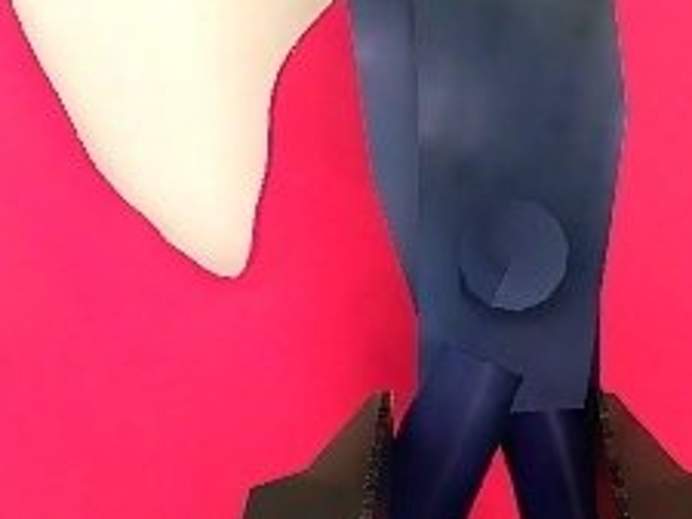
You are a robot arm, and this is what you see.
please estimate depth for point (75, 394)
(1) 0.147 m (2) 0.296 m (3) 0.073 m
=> 2
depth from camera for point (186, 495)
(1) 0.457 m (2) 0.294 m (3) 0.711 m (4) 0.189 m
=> 2
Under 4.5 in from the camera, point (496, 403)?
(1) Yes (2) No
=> 2
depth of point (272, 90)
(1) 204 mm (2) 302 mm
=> 2
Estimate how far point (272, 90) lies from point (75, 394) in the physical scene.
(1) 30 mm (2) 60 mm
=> 2
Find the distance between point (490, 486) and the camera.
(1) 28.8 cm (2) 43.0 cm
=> 1
